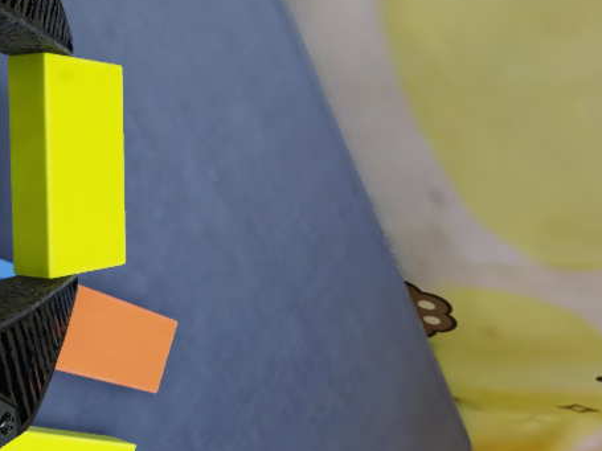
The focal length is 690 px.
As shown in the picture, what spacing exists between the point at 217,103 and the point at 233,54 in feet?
0.084

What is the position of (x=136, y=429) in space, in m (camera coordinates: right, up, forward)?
(-0.065, -0.081, 0.277)

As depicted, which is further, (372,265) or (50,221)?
(372,265)

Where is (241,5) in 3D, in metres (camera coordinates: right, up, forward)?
(-0.027, 0.101, 0.314)

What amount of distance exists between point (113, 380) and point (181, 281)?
59 millimetres

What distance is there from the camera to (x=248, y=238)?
329mm

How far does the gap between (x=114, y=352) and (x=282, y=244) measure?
127mm

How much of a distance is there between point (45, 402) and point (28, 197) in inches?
3.72

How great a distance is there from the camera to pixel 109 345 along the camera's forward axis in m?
0.244

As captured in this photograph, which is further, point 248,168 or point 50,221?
point 248,168

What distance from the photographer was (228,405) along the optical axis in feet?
1.064

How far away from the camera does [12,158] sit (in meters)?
0.179

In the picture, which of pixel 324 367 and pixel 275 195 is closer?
pixel 275 195

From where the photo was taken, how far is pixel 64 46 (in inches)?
6.88

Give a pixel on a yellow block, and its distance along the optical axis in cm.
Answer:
[53,232], 17.6 cm

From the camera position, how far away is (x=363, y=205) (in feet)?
1.386

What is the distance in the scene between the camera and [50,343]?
166mm

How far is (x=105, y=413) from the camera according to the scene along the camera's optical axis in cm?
26.3
